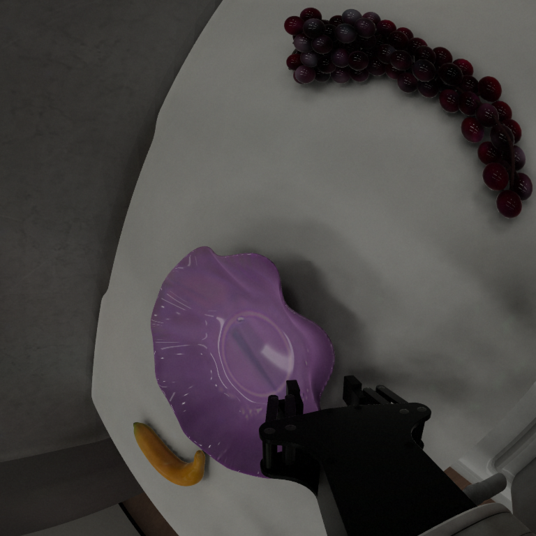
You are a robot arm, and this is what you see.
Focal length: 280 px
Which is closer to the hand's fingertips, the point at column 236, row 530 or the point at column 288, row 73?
The point at column 288, row 73.
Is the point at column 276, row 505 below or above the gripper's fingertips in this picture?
Below.
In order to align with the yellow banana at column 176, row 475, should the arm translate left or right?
Left.
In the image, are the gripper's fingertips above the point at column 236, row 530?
Yes.
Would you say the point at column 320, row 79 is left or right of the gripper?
Right.
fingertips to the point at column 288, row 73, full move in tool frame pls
1.3 cm left, 30.2 cm up and 6.5 cm forward.
